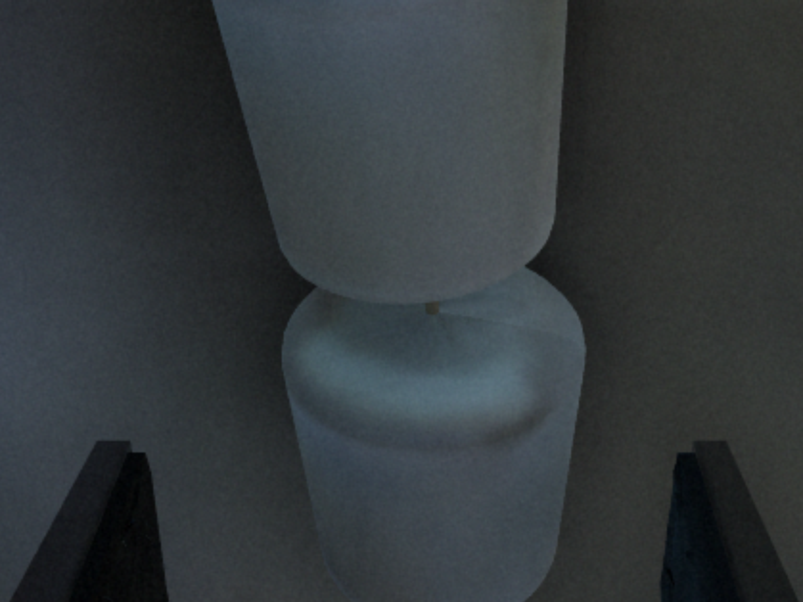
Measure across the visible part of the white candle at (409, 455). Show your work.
Real size ≈ 3.4 cm
Endpoints: (303, 467), (572, 439)
Size in pixels = √((572 − 303)² + (467 − 439)²) = 270 px
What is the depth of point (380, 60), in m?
0.115
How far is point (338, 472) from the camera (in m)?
0.148
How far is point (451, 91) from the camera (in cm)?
11.8
